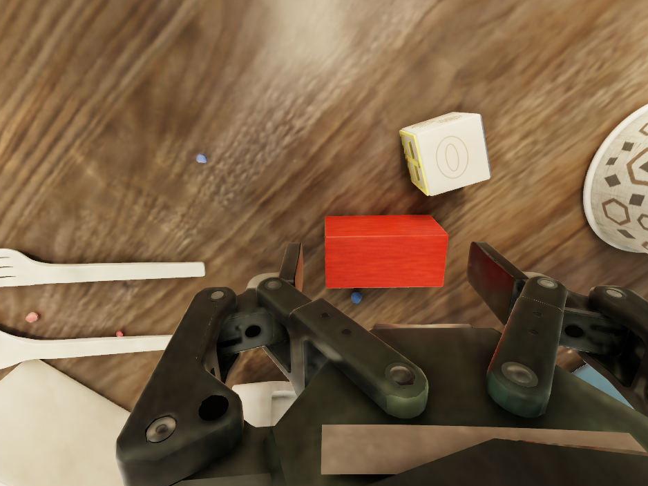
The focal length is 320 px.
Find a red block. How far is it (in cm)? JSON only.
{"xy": [347, 256], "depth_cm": 15.9}
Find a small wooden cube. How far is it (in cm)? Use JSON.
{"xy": [456, 148], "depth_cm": 14.1}
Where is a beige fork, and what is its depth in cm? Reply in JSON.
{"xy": [25, 272], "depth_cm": 19.2}
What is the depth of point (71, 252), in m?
0.19
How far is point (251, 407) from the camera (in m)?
0.17
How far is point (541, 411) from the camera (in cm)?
6.6
